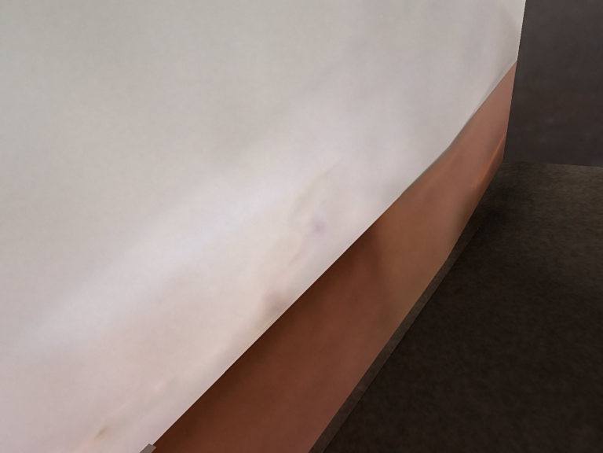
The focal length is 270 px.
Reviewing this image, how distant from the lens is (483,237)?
5.581ft

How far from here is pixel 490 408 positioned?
104.9 cm

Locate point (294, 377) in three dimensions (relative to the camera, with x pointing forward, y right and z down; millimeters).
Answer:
(901, -25, 504)

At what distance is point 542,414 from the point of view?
0.99m

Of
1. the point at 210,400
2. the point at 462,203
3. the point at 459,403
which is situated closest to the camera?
the point at 210,400

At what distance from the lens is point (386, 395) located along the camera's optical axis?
3.891 feet

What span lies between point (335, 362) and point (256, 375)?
0.41 metres

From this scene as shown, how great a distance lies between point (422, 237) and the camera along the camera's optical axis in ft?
4.32

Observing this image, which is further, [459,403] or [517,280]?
[517,280]

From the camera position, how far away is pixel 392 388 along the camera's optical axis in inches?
47.34

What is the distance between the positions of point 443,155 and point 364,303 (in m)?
0.76

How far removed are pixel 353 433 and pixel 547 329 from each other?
3.183 ft

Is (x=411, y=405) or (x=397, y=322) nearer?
(x=411, y=405)

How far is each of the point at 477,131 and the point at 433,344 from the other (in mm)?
1191

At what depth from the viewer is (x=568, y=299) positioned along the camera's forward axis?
1.27 m

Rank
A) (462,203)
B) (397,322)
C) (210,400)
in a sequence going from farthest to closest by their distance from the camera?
(462,203) > (397,322) > (210,400)

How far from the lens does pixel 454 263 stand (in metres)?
1.62

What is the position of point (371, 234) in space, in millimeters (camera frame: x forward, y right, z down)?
(992, 259, 30)

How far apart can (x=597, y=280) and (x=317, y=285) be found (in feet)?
4.77

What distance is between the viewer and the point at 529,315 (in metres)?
1.27

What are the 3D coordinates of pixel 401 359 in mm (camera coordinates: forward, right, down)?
(1287, 479, 633)

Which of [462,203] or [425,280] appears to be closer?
[425,280]

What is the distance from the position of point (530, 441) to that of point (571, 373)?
1.085 feet
